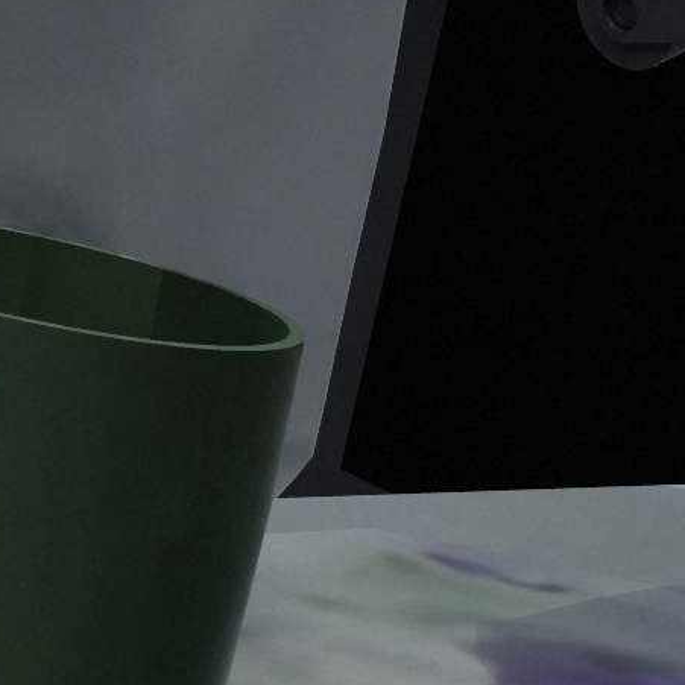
What's the range from the camera to the surface at (325, 318)?
=> approximately 54.2 cm
closest to cam between the surface at (224, 552) and the surface at (18, 99)?
=> the surface at (224, 552)
which is deeper the surface at (617, 61) or the surface at (230, 623)
=> the surface at (617, 61)
If you measured straight from the surface at (67, 15) to the surface at (18, 99) with a ruler, what would you get?
=> approximately 2.1 cm
Does the camera see the surface at (67, 15) from a shorter distance than the surface at (228, 404)? True or false?
=> false
Measure the surface at (230, 623) to the surface at (325, 318), straight line.
=> approximately 20.7 cm
Compute the norm of the vector from the surface at (617, 61) to the surface at (224, 552).
=> approximately 71.0 cm
